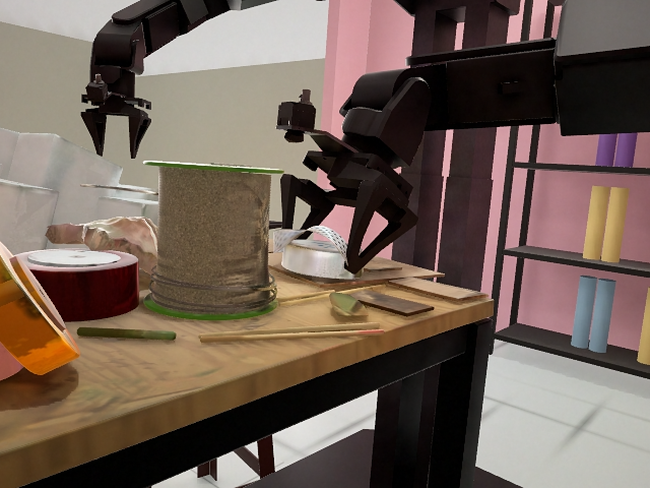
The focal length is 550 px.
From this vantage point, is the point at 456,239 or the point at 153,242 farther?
the point at 456,239

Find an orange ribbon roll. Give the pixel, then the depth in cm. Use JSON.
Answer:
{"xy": [8, 301], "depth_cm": 22.0}

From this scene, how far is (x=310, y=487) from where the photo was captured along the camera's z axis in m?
1.139

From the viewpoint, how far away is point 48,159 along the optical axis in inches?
17.91

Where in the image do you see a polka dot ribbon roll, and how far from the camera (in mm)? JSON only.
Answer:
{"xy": [321, 258], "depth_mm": 491}

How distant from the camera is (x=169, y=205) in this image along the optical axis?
0.369 meters

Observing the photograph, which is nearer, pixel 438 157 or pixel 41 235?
pixel 41 235

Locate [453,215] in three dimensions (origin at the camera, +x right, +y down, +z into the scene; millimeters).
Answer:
(209, -47, 898)

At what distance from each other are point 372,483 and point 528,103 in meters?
0.790

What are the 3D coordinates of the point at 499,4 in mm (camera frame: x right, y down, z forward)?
(266, -366, 845)

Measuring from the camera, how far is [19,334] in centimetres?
22.1

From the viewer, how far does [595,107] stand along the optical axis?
487 millimetres

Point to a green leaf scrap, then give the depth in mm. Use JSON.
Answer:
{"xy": [342, 308], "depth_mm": 395}

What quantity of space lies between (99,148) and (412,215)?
67.1cm

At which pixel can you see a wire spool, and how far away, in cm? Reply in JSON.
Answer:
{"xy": [233, 277], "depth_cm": 37.2}

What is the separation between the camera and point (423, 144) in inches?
36.67

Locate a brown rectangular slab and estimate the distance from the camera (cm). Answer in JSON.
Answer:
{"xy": [402, 308], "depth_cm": 41.5}

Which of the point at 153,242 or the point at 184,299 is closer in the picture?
the point at 184,299

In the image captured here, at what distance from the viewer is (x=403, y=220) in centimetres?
49.6

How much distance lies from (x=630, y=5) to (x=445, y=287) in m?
0.280

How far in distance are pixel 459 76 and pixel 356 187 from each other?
15.6 centimetres

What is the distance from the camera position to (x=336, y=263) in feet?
1.617
